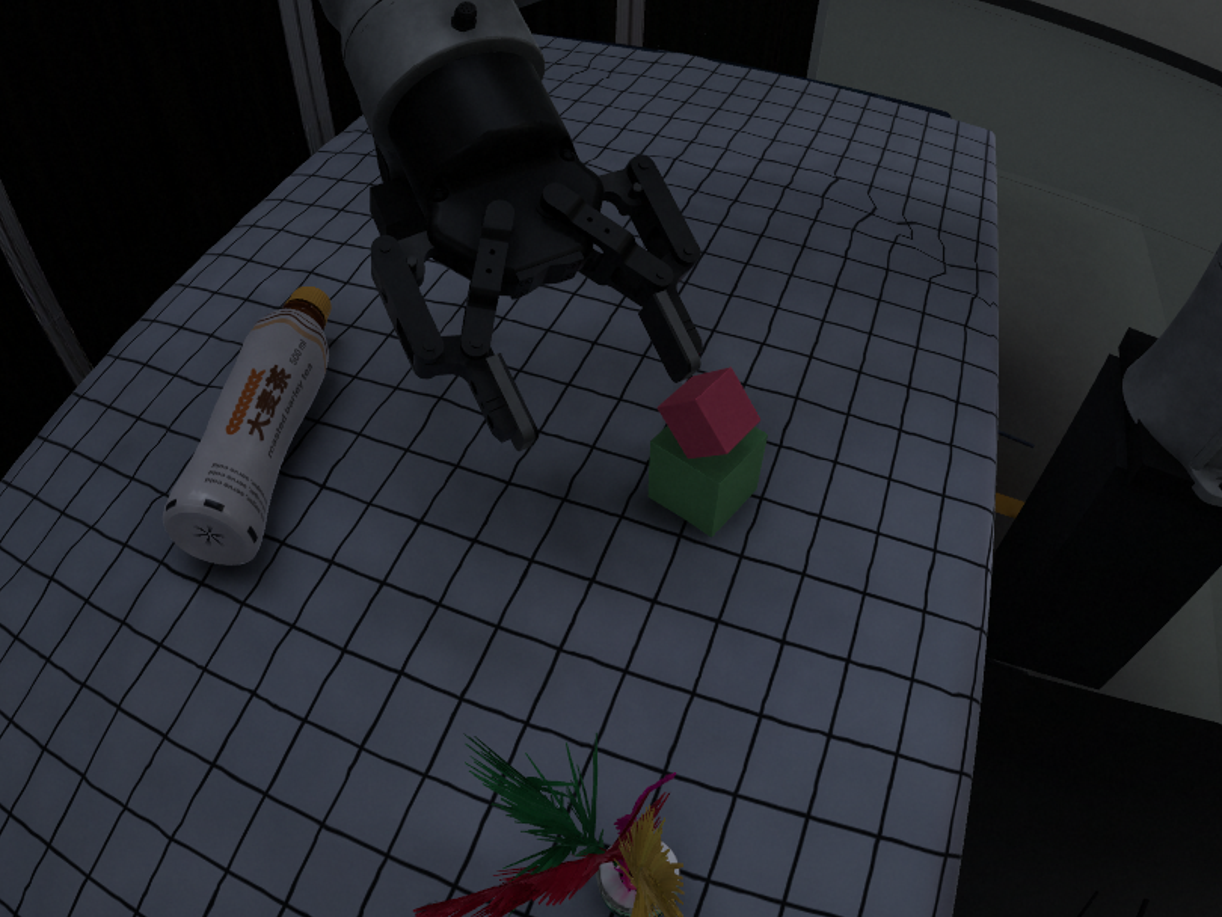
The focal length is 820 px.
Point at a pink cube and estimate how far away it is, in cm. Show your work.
Location: (721, 418)
Edge pixels: (674, 436), (745, 393)
Apparent size = √((745 − 674)² + (436 − 393)²) = 83 px
Actual size ≈ 4.6 cm
Depth = focal length × actual size / apparent size = 820 × 4.6 / 83 = 45.4 cm
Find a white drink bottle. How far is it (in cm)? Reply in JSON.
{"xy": [243, 468], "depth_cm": 42.7}
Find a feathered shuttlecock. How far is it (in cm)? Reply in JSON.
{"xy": [649, 892], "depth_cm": 22.1}
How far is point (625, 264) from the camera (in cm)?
34.3
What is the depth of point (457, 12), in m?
0.29
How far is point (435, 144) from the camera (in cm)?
30.6
